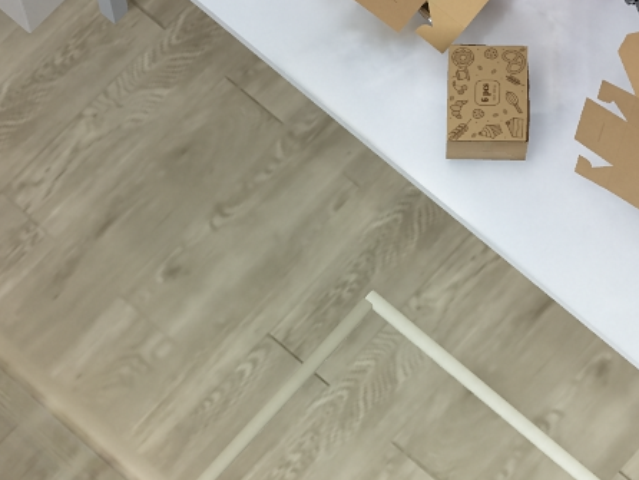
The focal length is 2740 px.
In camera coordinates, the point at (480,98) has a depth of 4.3m.
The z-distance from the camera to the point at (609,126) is 4.1m.
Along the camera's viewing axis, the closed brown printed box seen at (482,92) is 4.3m out.
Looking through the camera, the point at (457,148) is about 4.3m away.
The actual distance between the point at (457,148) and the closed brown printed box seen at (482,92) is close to 0.1m.
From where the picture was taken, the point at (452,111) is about 4.3m away.
